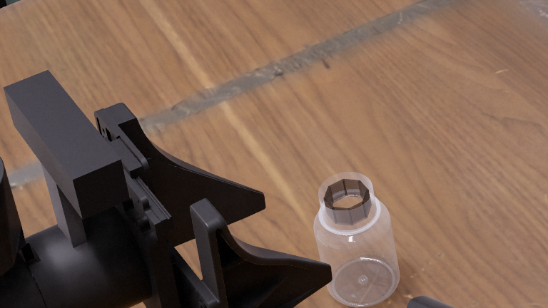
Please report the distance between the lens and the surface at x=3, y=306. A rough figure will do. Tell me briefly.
Maybe 68 centimetres.
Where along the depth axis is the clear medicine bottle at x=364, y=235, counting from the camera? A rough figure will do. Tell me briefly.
Close to 78 centimetres.
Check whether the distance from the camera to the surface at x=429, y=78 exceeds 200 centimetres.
Nope
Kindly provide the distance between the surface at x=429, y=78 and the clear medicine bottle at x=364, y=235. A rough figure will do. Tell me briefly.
22 centimetres
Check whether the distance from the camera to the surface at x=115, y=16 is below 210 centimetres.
Yep
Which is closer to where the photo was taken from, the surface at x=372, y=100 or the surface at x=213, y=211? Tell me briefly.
The surface at x=213, y=211.
